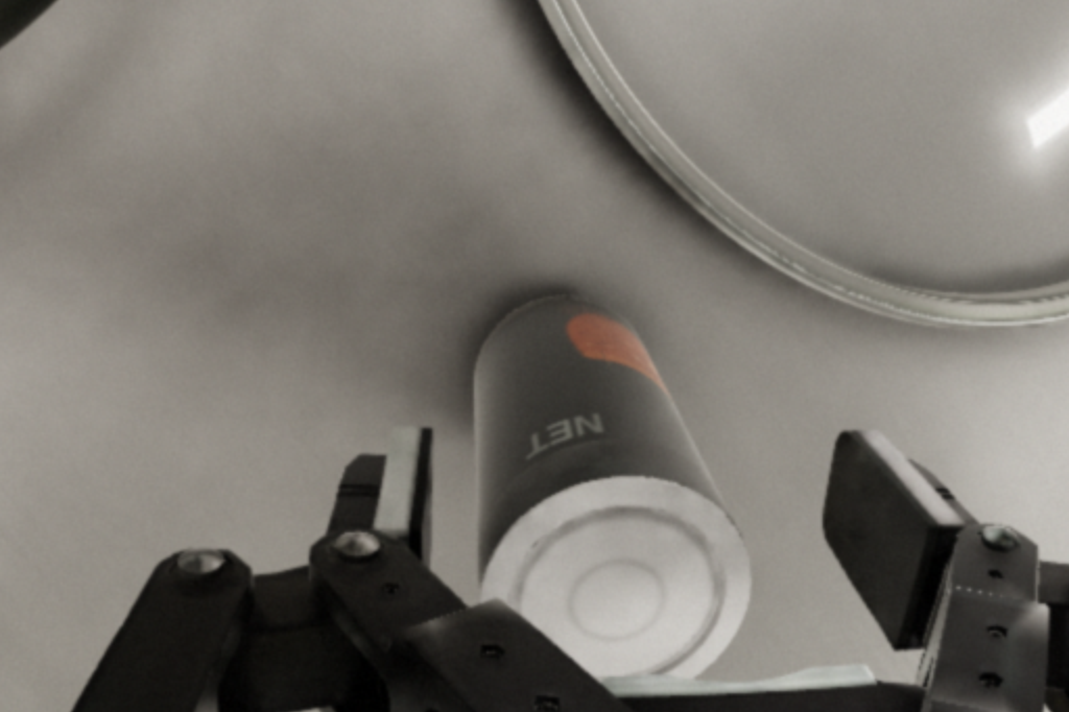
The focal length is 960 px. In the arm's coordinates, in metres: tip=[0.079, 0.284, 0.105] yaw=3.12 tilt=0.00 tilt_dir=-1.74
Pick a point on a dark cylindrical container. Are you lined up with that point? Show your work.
Dark cylindrical container: pixel (537, 358)
Spot straight below the gripper: (593, 355)
Offset right in the image ≈ -0.015 m
Offset up in the image ≈ 0.012 m
Image right, in the arm's axes = (cos(yaw), sin(yaw)) = (cos(3.12), sin(3.12)) = (-1.000, 0.022)
Image up, in the arm's axes = (-sin(yaw), cos(yaw)) = (-0.022, -1.000)
Move = offset right * image right + offset up * image up = -0.015 * (-1.000, 0.022) + 0.012 * (-0.022, -1.000) = (0.015, -0.012) m
Goal = tip + move = (0.079, 0.284) + (0.015, -0.012) = (0.094, 0.272) m
Distance to move = sqrt(0.015^2 + (-0.012)^2) = 0.019 m
Lined up (within 0.02 m)? 0.019 < 0.02, so yes
